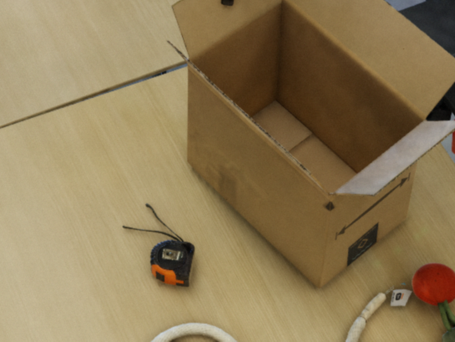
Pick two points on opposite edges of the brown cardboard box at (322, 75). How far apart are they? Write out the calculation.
Real size ≈ 42.7 cm
Endpoints: (215, 189), (390, 4)
Apparent size = √((390 - 215)² + (189 - 4)²) = 255 px
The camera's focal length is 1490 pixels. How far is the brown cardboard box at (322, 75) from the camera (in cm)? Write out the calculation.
Depth = focal length × real size / apparent size = 1490 × 42.7 / 255 = 249.5 cm
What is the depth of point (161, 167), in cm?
255.8
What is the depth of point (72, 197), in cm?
251.7
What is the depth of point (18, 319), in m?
2.367
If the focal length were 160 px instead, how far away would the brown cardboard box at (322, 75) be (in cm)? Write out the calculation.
Depth = focal length × real size / apparent size = 160 × 42.7 / 255 = 26.8 cm
